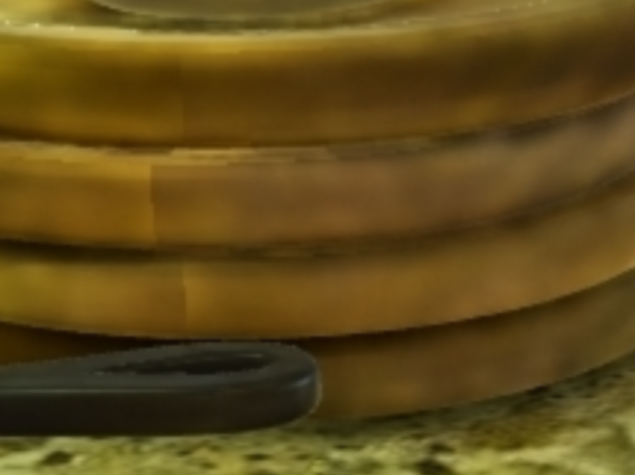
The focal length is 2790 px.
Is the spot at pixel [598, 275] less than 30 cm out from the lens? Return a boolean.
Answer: False
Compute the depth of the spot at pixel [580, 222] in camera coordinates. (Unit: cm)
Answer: 54.5 cm, roughly.
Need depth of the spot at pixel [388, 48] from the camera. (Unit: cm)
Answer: About 51.1 cm.
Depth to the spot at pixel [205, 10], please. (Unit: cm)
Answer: Estimated at 54.3 cm.
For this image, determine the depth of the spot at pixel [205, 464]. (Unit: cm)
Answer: I'd estimate 52.5 cm.
